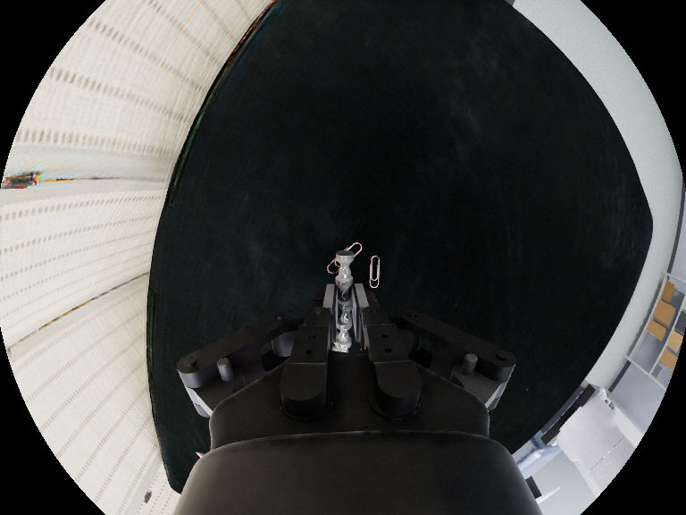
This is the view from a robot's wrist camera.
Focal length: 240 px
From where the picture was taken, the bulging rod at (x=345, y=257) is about 139 millimetres away.
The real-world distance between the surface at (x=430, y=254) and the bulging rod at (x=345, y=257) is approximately 87 millimetres.
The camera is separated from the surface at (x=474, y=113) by 158 millimetres.
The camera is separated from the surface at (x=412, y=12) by 131 millimetres.
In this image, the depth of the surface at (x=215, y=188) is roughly 173 millimetres.
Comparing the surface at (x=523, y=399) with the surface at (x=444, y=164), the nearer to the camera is the surface at (x=444, y=164).
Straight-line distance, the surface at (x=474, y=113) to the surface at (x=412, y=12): 114 millimetres.
